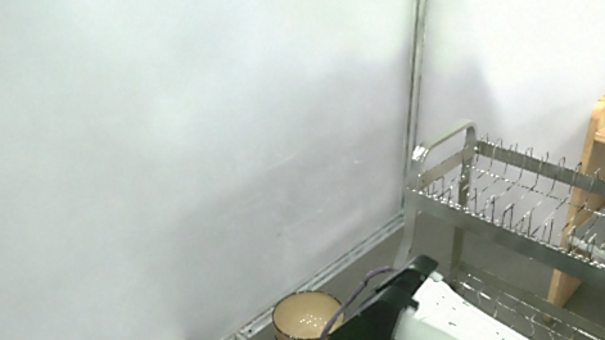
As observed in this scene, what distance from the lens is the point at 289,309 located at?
1003 mm

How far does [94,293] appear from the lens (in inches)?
33.74

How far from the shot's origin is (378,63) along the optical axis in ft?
3.943

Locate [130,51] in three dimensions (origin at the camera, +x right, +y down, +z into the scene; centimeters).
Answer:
(-24.3, -17.2, 76.0)

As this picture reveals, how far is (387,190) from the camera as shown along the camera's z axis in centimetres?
142.3

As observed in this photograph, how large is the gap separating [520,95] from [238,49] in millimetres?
673

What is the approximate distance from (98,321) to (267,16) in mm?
580

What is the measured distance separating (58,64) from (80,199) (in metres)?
0.199

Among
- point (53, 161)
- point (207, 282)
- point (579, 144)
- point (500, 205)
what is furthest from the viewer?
point (500, 205)

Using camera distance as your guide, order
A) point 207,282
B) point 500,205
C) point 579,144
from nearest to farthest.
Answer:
point 207,282 < point 579,144 < point 500,205

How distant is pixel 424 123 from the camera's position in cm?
137.7

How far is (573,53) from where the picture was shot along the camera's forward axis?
104.0 centimetres

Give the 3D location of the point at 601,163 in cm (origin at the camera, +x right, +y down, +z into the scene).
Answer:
(57.3, -1.3, 93.7)

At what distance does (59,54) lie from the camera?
0.694 m

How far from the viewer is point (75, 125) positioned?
29.19 inches

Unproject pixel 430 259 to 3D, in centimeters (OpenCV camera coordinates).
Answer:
(14.0, 9.5, 54.9)

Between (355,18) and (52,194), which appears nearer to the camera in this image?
(52,194)

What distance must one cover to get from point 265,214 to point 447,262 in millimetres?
467

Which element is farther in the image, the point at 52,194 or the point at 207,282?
the point at 207,282

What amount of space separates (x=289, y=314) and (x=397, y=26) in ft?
2.295

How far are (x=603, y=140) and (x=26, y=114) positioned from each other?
2.874 ft

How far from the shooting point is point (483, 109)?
123.7 centimetres

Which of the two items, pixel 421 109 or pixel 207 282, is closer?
pixel 207 282
